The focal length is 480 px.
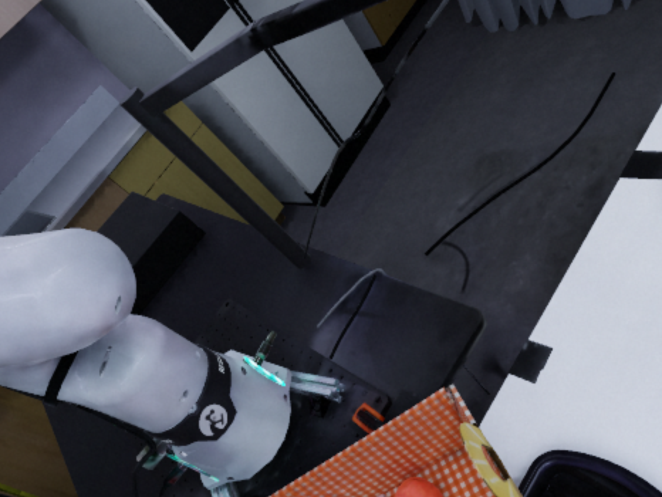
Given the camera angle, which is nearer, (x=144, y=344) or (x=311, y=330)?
(x=144, y=344)

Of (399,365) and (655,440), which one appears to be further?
(399,365)

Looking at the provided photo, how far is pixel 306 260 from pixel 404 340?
28.8cm

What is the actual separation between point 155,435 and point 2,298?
256mm

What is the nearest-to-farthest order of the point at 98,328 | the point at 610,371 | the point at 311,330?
the point at 98,328 < the point at 610,371 < the point at 311,330

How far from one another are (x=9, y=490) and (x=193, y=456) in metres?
0.375

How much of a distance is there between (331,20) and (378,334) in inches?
16.23

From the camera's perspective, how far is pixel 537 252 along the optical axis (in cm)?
158.4

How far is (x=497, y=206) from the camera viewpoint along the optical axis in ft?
5.931

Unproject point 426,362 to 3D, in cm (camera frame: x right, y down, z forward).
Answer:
(12.6, 15.1, 62.1)

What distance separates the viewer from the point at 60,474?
1937 millimetres

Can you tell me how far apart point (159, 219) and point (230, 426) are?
0.725m

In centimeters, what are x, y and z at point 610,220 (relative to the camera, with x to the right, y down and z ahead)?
(37.5, -3.7, 63.4)

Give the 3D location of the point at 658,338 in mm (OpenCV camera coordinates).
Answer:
(361, 100, 513)

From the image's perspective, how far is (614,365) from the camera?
1.713 ft

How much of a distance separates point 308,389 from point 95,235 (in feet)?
1.161

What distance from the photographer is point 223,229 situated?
1162 millimetres

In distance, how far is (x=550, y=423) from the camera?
524 mm

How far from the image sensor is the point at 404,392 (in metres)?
0.614

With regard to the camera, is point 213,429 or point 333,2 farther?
point 213,429

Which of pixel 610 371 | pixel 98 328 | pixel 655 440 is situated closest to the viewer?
pixel 98 328

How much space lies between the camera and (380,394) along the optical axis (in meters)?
0.620

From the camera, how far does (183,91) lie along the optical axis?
2.095 ft
